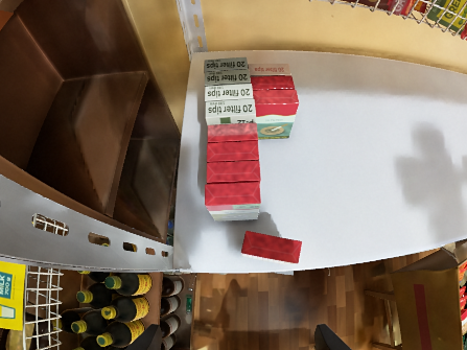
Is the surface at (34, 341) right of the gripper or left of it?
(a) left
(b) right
a
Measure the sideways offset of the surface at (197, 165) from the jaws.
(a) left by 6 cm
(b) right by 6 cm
a
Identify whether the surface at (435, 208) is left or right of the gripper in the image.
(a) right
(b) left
a
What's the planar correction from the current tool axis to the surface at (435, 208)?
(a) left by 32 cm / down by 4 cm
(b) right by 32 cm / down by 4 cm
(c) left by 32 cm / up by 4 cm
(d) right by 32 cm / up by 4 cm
b
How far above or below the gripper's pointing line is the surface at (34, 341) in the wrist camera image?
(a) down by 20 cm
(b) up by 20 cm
a
